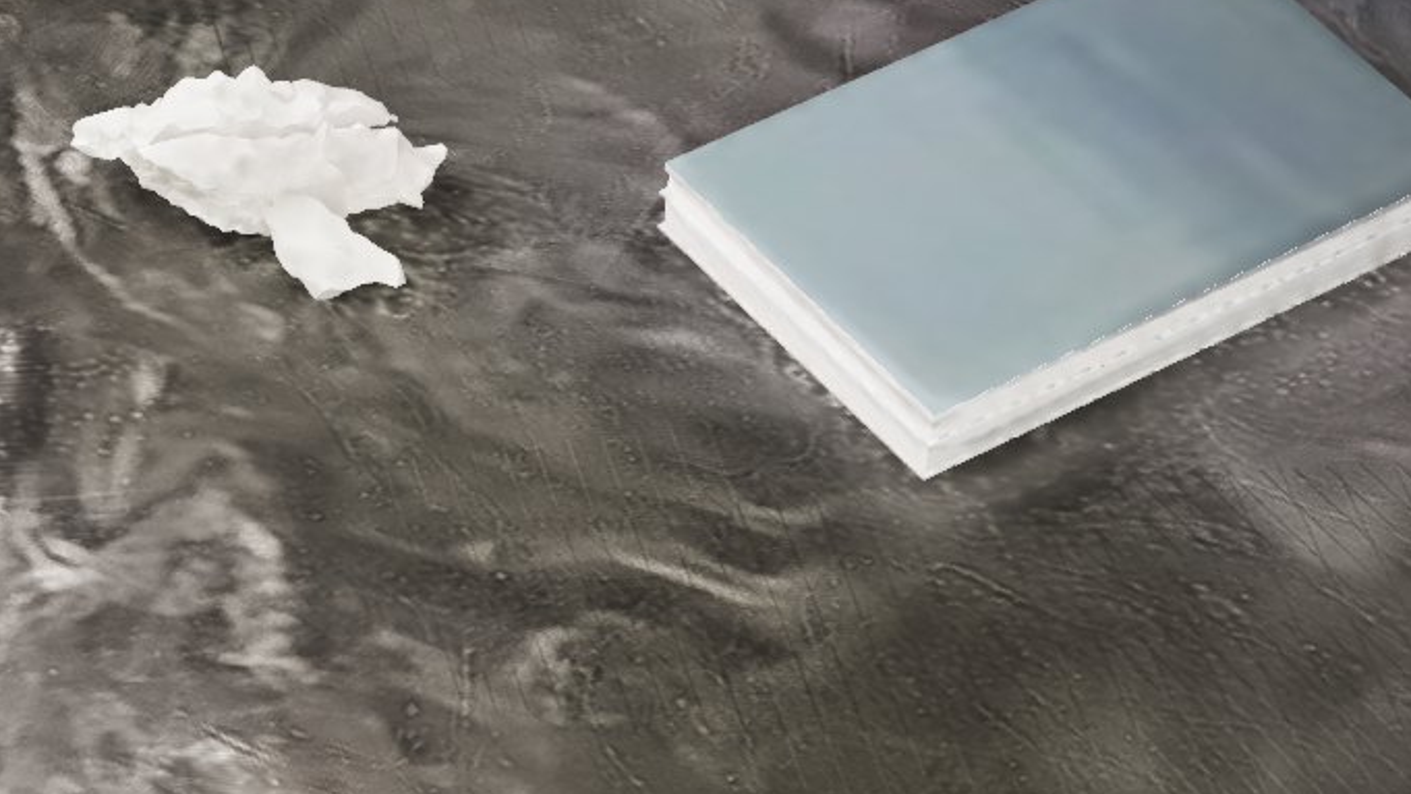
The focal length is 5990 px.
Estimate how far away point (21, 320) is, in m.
1.950
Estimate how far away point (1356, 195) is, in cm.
195.9
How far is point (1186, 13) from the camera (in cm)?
203.3
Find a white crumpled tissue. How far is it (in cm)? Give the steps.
Pixel: (266, 150)
Opposite edges: (222, 231), (315, 83)
Size in pixels = sqrt((315 - 222)**2 + (231 - 83)**2) = 175 px
Physical size ~ 6.1 cm
Distance from the camera = focal length * physical size / size in pixels = 5990 * 6.1 / 175 = 208.8 cm
